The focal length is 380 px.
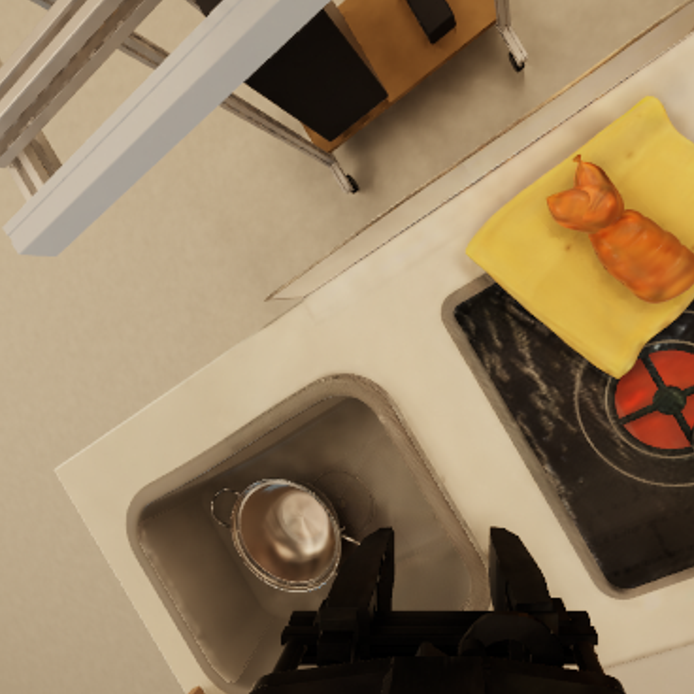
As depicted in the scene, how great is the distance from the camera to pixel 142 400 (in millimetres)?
1366

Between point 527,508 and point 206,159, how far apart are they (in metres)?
1.163

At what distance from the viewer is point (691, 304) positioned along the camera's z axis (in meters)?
0.143

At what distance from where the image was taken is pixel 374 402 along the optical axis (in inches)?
9.10

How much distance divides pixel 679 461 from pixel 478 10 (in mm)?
869

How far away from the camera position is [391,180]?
2.894ft

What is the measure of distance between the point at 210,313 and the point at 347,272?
1.020 metres

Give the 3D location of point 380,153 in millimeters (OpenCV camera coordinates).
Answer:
(101, -461, 884)

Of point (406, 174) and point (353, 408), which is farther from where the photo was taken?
point (406, 174)

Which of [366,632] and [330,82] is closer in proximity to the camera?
[366,632]

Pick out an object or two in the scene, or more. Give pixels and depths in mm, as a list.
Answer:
- pot (281, 542): 372 mm
- orange toy (625, 234): 137 mm

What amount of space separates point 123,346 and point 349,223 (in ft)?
2.648

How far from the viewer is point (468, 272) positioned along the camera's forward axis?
196mm

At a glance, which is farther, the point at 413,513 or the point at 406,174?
the point at 406,174

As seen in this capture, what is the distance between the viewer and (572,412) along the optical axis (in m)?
0.179

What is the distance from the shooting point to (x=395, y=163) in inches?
34.28

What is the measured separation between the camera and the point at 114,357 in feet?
4.545

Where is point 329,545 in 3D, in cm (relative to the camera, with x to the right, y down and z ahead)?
(-0.2, 16.5, 34.9)
